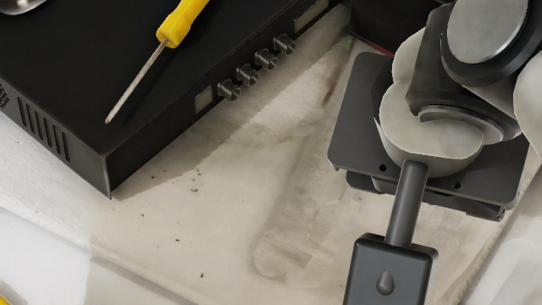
- So how far is the surface at (312, 34) from the small yellow screwdriver at (185, 13)? Round it.
- Straight line: 0.1m.
- Looking at this photo, is the surface at (312, 34) or the surface at (395, 118) farther from where the picture was taken?
- the surface at (312, 34)
- the depth at the small yellow screwdriver at (185, 13)? Round it.
- It's about 1.3m away.
- For this image, determine the depth of the surface at (111, 85). Round it.
- It's 1.2m away.
- Does the surface at (123, 63) fall at a range of less than 1.8m from the camera?
- yes
